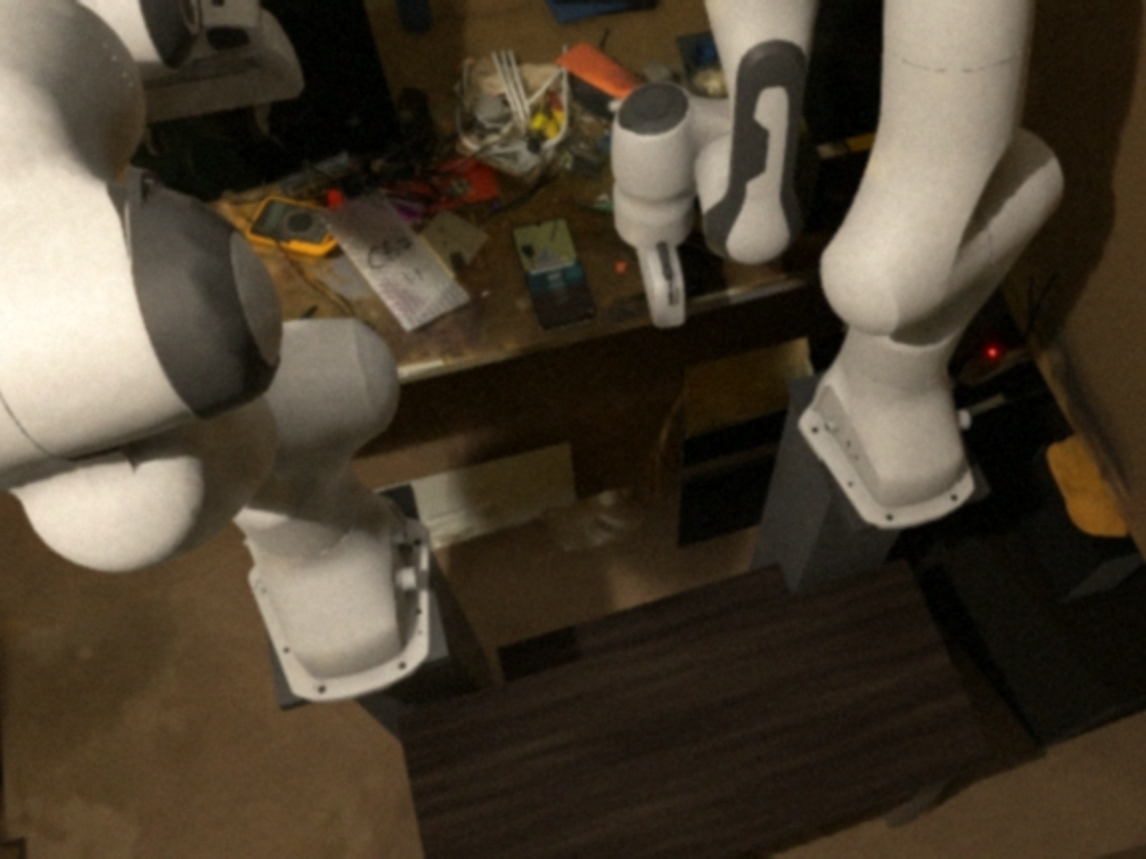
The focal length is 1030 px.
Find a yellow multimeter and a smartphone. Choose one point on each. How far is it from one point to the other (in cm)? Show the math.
Yellow multimeter: at (281, 215), depth ≈ 128.0 cm
Smartphone: at (566, 279), depth ≈ 129.1 cm
Gap across the image ≈ 35.9 cm
Depth gap = 129.1 - 128.0 = 1.1 cm
Total distance = √(gap across the image² + depth gap²) = √(35.9² + 1.1²) = 35.9 cm
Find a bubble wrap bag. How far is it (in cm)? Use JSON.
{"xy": [426, 291], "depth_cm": 126.2}
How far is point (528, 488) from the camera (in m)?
1.94
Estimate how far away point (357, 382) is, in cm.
78.4
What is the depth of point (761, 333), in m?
2.14
